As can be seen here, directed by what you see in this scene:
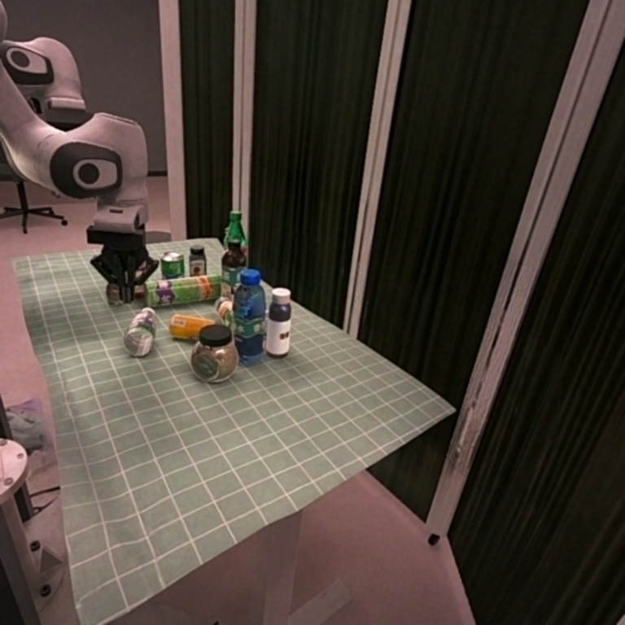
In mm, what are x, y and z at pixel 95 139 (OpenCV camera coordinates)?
(-343, -273, 669)

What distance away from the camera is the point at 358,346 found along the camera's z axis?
1015 millimetres

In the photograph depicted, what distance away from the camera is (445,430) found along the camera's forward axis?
127.1 centimetres

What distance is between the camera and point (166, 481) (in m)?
0.619

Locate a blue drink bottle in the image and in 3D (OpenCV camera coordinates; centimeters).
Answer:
(253, 308), at (-11.7, -0.9, 84.2)

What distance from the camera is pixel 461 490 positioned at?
51.22 inches

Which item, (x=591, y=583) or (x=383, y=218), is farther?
(x=383, y=218)

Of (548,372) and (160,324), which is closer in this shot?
(548,372)

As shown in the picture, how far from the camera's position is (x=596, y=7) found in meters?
0.782

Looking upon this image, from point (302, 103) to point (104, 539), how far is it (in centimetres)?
128.4

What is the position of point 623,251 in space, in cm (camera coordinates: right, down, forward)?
(54.9, -10.8, 74.7)

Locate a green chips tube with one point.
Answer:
(186, 287)

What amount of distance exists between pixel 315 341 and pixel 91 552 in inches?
23.97

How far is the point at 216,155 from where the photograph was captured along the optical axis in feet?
5.373

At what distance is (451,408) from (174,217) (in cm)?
155.7

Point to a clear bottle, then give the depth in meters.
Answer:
(144, 322), 0.904 meters

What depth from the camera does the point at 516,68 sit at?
35.94 inches

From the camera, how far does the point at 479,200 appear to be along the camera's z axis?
40.91 inches

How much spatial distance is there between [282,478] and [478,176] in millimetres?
828
